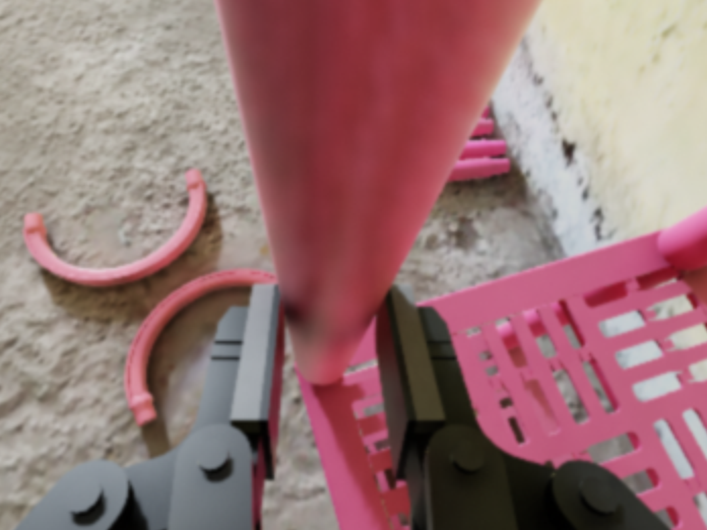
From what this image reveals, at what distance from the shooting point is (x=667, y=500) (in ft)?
0.729

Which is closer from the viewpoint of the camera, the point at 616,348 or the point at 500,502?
the point at 500,502

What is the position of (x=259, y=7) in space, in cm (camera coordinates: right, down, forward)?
(-0.6, -1.5, 2.6)

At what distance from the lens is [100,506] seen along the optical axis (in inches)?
2.68

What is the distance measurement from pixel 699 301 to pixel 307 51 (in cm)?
28.9

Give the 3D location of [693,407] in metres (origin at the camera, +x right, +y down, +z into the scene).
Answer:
(0.156, 0.065, 0.237)

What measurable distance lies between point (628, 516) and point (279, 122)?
76 mm

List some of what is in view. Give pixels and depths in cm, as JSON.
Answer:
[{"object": "pink curved handle", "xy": [165, 256], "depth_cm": 52.7}]

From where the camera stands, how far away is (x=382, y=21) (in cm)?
2.5

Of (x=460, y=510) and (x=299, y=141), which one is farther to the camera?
(x=460, y=510)

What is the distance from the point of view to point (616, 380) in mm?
238

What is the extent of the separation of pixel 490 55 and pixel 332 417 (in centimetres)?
20.8

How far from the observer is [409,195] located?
0.151ft

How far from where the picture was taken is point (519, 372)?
0.235 meters

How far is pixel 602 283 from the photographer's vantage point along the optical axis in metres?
0.254

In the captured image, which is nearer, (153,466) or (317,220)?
(317,220)

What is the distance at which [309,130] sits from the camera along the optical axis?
0.035 meters
